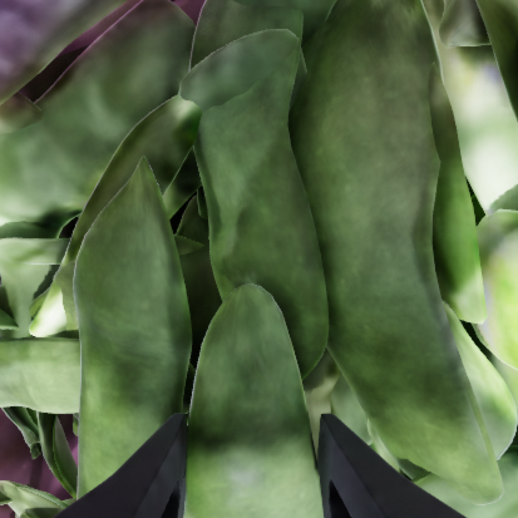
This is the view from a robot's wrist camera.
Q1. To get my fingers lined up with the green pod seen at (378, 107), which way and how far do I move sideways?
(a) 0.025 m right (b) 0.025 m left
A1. a

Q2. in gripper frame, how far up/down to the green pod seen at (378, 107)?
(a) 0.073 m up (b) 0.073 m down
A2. a

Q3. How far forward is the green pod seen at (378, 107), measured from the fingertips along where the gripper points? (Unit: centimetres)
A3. 0.9 cm

